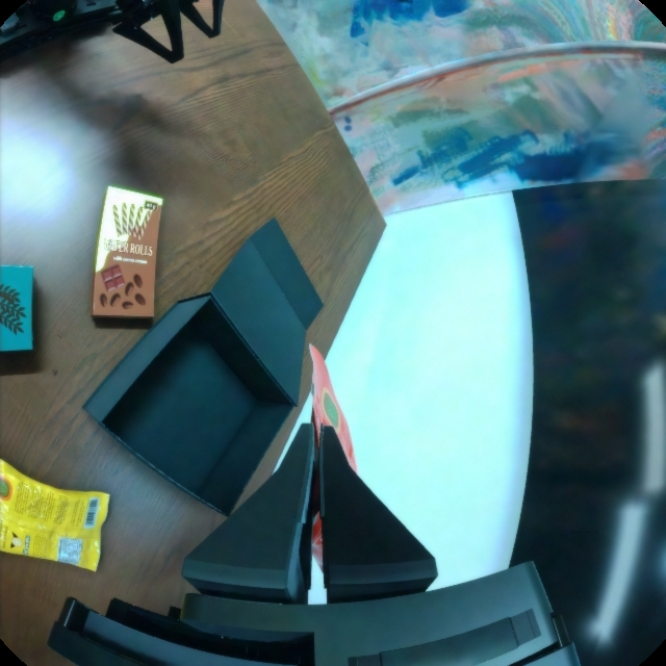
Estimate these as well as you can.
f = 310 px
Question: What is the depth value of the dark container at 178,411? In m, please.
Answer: 0.355 m

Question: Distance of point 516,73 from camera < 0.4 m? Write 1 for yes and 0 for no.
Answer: 0

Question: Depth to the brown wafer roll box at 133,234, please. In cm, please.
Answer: 29.3 cm

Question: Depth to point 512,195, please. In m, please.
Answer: 0.833 m

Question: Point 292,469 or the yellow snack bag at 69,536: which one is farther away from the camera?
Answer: The yellow snack bag at 69,536

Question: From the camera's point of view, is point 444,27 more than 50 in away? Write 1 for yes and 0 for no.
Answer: 0

